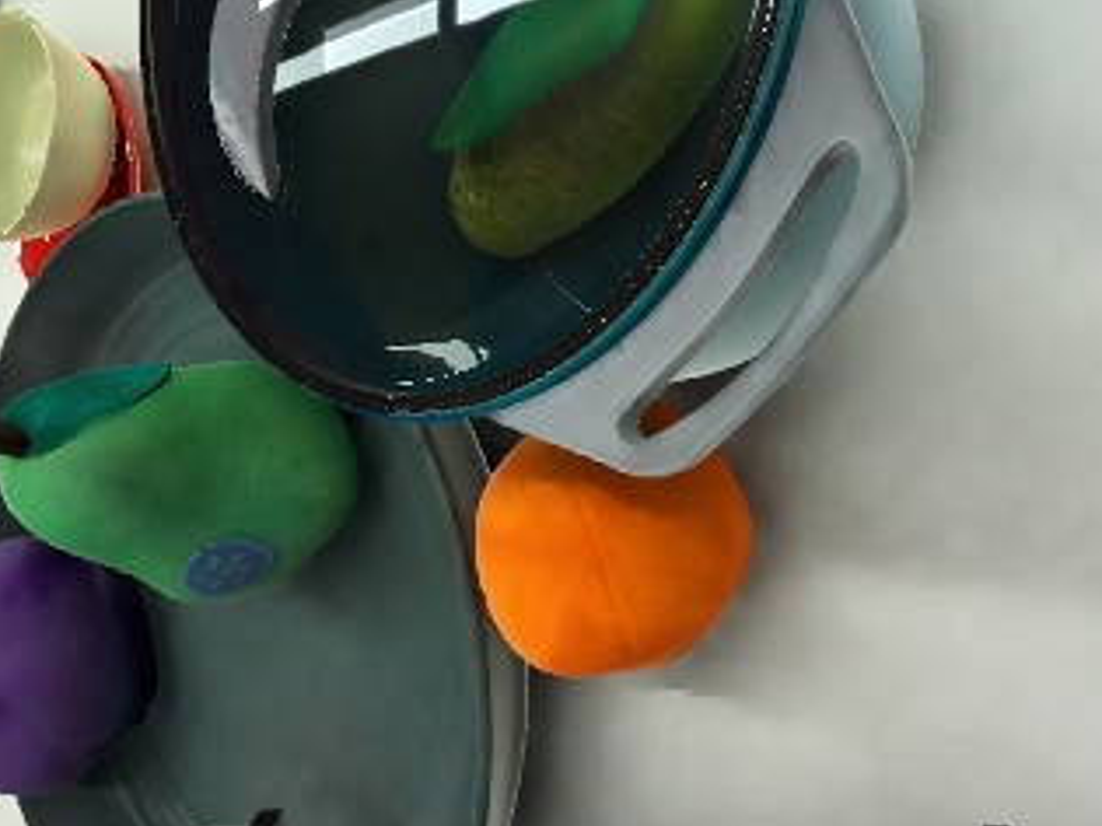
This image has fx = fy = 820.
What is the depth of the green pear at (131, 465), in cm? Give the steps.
Physical span ≈ 4.9 cm
Edges: (128, 364), (136, 577)
Span in the image = √((136 − 128)² + (577 − 364)²) = 213 px
Depth = focal length × physical span / span in the image = 820 × 4.9 / 213 = 18.9 cm
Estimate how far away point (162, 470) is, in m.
0.180
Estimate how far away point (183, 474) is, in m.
0.183
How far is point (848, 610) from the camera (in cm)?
16.3
